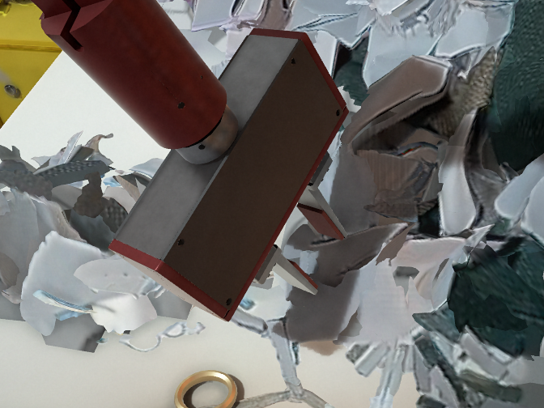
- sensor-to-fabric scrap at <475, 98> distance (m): 0.473
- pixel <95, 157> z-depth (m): 0.517
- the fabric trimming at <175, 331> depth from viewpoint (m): 0.466
